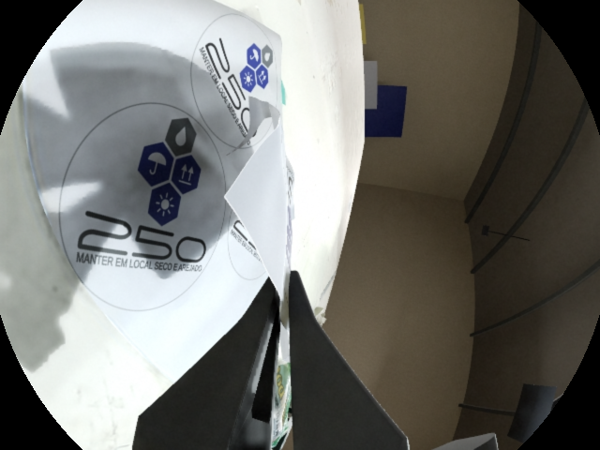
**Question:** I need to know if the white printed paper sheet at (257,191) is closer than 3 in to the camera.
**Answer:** yes

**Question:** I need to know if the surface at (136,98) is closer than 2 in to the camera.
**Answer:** no

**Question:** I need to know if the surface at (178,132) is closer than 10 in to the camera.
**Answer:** yes

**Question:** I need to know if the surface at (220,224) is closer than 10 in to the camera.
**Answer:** yes

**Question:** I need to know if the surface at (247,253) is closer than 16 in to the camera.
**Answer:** yes

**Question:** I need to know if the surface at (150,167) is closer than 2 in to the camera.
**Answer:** no

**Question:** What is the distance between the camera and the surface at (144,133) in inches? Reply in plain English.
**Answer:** 3.3 in.

